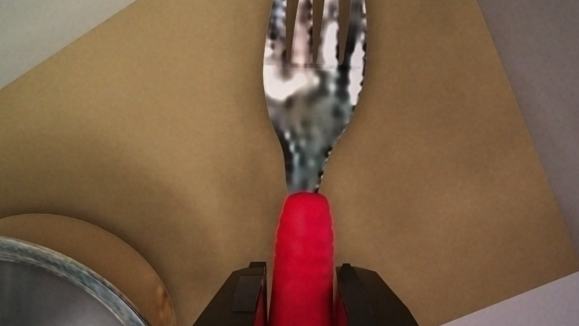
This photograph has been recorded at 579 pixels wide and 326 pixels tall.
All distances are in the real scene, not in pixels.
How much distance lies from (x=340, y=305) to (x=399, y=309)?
15 millimetres

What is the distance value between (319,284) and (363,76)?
0.056 m

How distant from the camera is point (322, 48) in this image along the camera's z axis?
4.33 inches

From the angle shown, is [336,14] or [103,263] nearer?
[336,14]

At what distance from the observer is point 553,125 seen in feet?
0.375

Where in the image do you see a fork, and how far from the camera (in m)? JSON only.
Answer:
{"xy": [325, 107], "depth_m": 0.114}

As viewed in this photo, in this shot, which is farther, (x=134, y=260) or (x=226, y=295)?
(x=134, y=260)

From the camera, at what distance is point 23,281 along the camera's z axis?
0.122 metres

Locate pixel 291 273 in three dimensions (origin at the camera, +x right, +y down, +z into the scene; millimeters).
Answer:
(1, 30, 116)

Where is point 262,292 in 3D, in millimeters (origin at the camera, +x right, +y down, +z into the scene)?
(-7, 35, 116)

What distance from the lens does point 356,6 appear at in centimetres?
10.2

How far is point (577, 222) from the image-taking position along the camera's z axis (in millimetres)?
131

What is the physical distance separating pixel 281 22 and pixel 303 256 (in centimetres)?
6.1

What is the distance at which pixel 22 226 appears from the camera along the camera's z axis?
0.135 m

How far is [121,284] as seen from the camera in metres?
0.131

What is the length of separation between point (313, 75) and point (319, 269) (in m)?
0.052

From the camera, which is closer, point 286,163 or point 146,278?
point 286,163

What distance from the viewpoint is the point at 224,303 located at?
0.342ft
